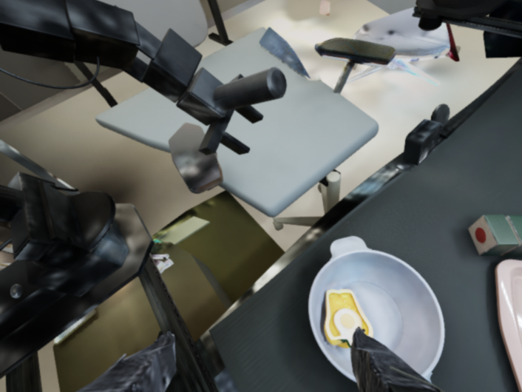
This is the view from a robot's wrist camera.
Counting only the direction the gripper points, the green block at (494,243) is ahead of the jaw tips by sixteen centimetres.
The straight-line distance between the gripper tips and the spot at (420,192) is thirty-three centimetres.
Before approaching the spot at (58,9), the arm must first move sixteen centimetres to the left and sixteen centimetres up.
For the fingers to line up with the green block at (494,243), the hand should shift twenty-four centimetres to the right.
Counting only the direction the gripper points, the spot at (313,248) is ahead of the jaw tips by twenty-one centimetres.
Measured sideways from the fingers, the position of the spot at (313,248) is five centimetres to the right.
